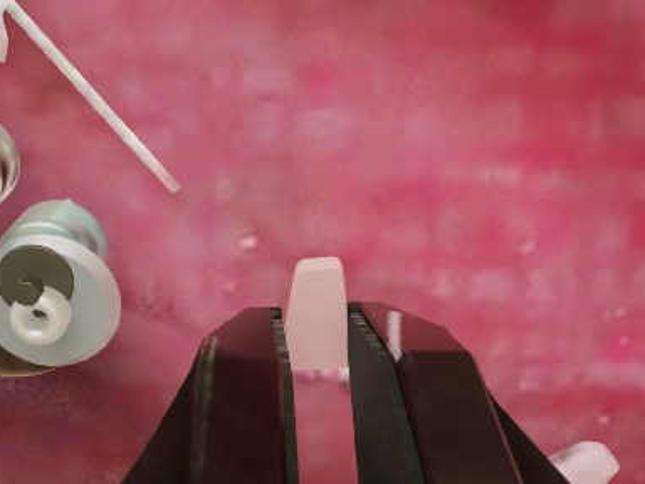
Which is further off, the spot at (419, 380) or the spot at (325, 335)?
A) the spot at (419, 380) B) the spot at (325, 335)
B)
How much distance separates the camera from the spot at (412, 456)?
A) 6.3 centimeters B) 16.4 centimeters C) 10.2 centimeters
A)
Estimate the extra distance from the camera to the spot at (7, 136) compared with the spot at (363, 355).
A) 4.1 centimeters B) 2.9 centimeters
B)
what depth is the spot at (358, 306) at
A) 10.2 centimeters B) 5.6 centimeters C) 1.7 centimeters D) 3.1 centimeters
A)
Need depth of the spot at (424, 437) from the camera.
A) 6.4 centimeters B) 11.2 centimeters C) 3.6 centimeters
A)
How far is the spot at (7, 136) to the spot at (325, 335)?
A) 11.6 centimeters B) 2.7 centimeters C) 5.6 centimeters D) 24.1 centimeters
C)
